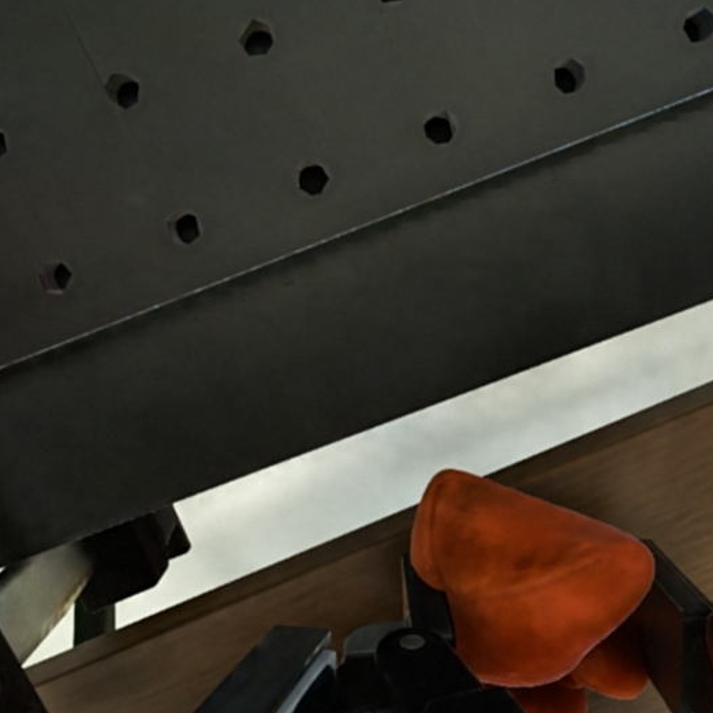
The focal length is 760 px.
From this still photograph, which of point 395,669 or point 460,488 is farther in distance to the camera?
point 460,488

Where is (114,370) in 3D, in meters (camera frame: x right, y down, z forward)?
(-0.049, 0.003, 0.160)

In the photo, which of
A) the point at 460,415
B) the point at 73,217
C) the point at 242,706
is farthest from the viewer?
the point at 460,415

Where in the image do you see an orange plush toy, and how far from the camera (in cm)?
[574, 589], 13.0 cm

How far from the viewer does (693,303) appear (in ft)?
0.52

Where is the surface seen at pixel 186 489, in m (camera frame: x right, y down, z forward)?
(-0.036, 0.029, 0.163)

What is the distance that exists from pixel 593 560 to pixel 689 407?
0.194 feet

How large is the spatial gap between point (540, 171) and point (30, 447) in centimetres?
11.9

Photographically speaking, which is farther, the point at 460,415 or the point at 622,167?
the point at 460,415

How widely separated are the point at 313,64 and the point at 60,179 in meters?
0.05

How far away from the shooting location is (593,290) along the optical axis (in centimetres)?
15.7

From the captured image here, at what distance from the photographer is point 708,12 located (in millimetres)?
139

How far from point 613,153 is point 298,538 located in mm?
814

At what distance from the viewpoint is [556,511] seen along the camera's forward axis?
15.0 cm

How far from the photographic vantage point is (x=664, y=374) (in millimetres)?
884

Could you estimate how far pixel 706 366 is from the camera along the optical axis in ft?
2.89

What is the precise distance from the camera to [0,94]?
142 millimetres

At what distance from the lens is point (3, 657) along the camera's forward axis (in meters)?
0.14
